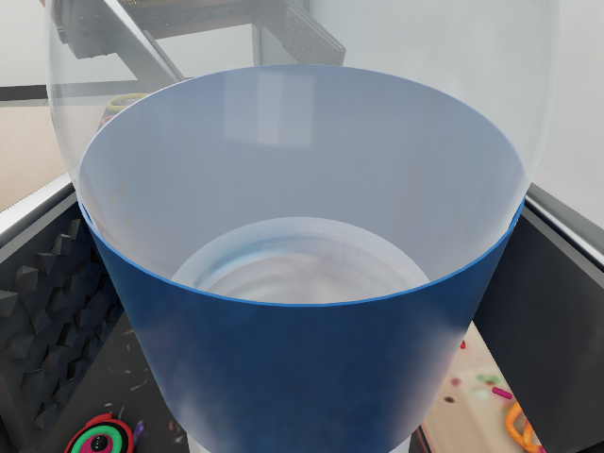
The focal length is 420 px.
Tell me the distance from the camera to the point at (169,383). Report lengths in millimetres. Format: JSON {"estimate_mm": 62}
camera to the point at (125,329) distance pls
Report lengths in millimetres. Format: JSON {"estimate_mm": 337}
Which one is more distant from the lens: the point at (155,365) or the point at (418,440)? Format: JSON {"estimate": "point at (418,440)"}
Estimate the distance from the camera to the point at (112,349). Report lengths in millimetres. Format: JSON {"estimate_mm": 323}
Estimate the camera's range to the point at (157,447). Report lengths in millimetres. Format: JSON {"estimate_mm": 269}
